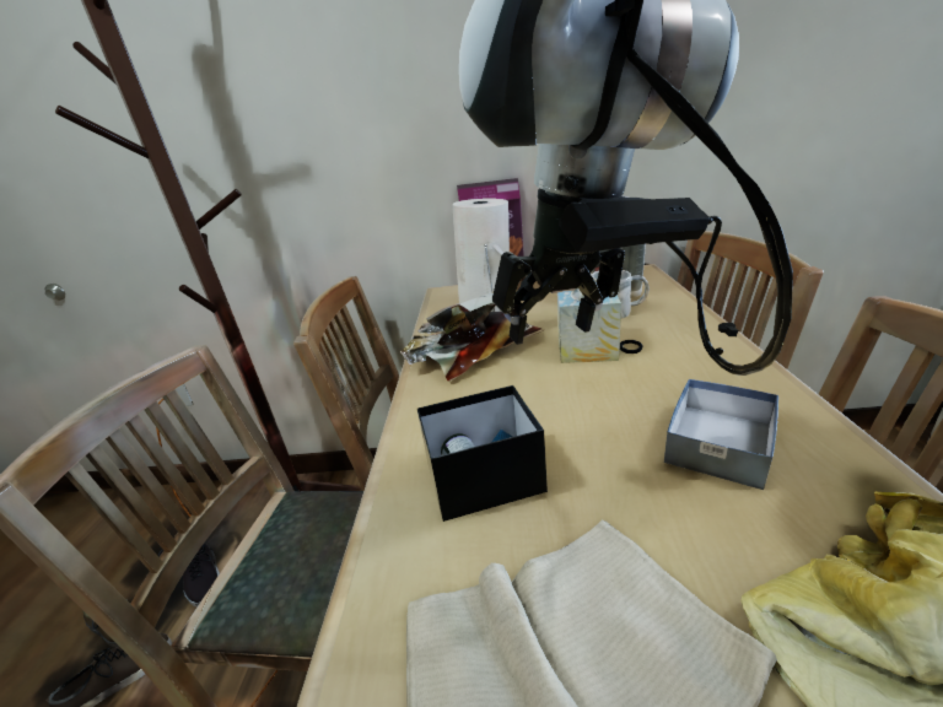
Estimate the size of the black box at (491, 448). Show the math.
Actual size ≈ 15.2 cm
Opposite edges: (428, 465), (543, 436)
Size in pixels = √((543 − 428)² + (465 − 436)²) = 119 px
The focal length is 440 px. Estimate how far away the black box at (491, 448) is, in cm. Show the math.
Distance = focal length × actual size ÷ size in pixels = 440 × 15.2 ÷ 119 = 56.2 cm
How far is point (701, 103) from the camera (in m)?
0.28
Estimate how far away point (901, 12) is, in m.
1.15
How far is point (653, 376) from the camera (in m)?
0.85
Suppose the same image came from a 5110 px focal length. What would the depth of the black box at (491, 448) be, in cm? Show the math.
Distance = focal length × actual size ÷ size in pixels = 5110 × 15.2 ÷ 119 = 652.7 cm
